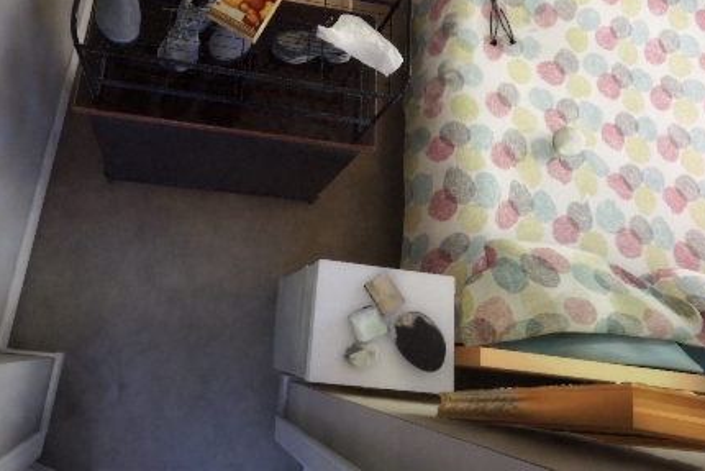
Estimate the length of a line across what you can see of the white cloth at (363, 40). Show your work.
True size ≈ 20.6 cm
Edges: (334, 25), (402, 62)
Size in the image = sqrt((402 - 334)^2 + (62 - 25)^2) = 77 px
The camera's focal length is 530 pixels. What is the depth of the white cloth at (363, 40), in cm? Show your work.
Distance = focal length * true size / size in the image = 530 * 20.6 / 77 = 141.8 cm
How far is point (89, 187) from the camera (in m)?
2.250
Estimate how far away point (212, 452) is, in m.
2.044
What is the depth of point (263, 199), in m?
2.380
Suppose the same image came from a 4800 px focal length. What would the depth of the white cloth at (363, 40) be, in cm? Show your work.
Distance = focal length * true size / size in the image = 4800 * 20.6 / 77 = 1284.2 cm
